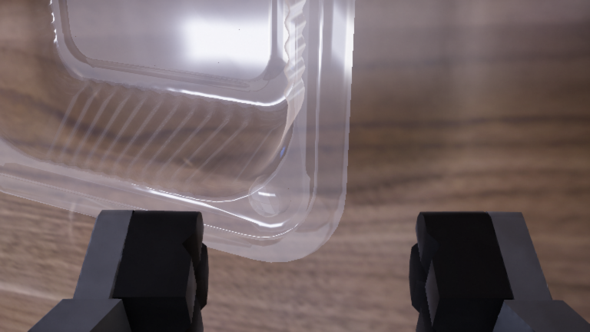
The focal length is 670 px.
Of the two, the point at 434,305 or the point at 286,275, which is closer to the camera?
the point at 434,305

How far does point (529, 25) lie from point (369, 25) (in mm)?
39

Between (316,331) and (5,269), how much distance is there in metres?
0.141

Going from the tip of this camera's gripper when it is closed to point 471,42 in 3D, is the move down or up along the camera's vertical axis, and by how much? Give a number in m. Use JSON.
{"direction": "up", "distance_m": 0.040}

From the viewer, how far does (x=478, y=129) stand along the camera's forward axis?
168mm

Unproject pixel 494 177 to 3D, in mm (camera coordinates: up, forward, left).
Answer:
(-3, 171, -51)

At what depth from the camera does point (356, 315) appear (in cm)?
20.6

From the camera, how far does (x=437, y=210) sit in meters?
0.181

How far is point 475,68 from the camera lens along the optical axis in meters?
0.163

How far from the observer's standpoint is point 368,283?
7.87 inches

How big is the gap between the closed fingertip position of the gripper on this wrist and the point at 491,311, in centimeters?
3.1

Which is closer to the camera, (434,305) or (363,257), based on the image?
(434,305)

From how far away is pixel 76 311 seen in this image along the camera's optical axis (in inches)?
3.29

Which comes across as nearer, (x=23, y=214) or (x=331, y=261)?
(x=331, y=261)

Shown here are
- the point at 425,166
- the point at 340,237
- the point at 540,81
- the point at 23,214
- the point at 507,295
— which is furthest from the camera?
the point at 23,214

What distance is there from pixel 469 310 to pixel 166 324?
4.0cm

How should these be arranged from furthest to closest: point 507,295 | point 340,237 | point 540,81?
point 340,237 → point 540,81 → point 507,295

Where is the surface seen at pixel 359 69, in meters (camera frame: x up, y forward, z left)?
(0.025, 0.176, -0.017)

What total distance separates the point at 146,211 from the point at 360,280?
115mm

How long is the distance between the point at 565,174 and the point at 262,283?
10.1 centimetres

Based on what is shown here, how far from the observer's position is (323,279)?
0.207 meters

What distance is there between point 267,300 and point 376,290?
40 millimetres

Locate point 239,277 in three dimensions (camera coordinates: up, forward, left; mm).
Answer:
(-37, 222, 18)

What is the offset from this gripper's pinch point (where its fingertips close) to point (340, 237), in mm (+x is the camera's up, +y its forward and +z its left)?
(-11, 93, -11)

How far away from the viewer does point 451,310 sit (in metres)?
0.087

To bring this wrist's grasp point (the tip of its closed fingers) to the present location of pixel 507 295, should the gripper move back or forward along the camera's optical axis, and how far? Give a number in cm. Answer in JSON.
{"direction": "back", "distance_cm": 2.0}

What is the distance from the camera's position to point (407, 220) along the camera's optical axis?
0.186m
